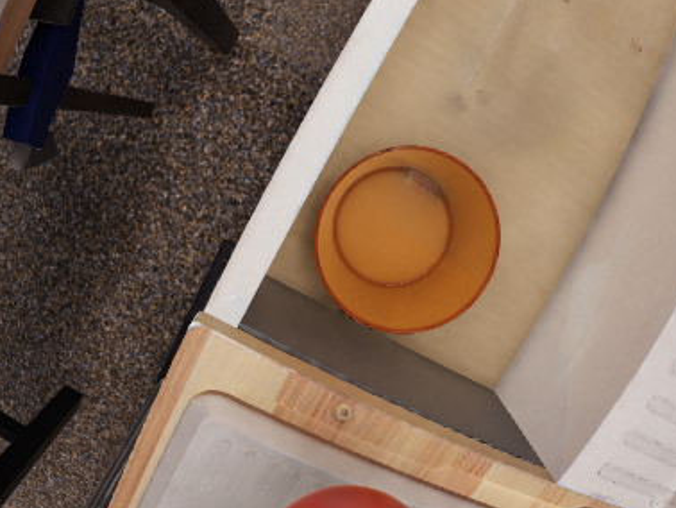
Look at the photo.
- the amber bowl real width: 81 millimeters
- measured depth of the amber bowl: 256 millimeters
